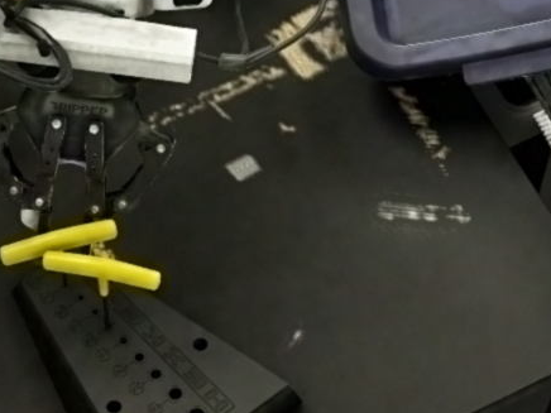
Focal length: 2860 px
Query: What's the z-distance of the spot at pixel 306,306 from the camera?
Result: Roughly 2.03 m.
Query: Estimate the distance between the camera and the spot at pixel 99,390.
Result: Roughly 1.95 m.
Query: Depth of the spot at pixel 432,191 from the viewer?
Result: Roughly 2.08 m.
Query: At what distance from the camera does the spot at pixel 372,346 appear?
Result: Roughly 2.02 m.
